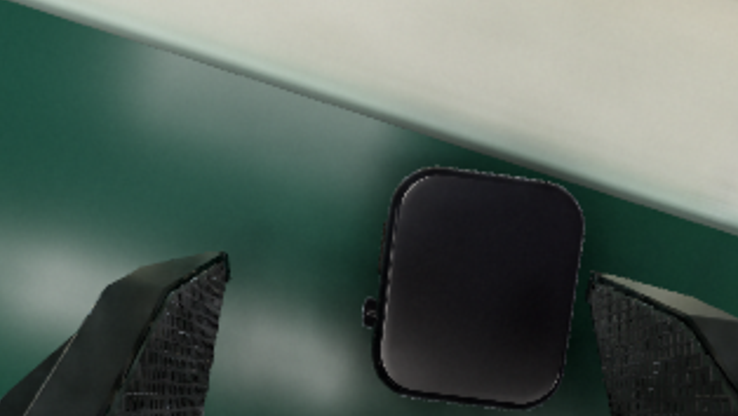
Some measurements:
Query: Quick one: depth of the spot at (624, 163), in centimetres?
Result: 13.3
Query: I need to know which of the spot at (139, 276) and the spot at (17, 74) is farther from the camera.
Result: spot at (17, 74)
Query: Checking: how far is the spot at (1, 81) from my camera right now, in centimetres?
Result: 13.2
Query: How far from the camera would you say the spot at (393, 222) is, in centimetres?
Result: 11.9
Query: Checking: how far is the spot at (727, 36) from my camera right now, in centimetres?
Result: 13.6
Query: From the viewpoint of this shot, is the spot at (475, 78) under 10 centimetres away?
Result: No.
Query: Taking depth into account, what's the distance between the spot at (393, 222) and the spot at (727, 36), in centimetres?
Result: 8.4
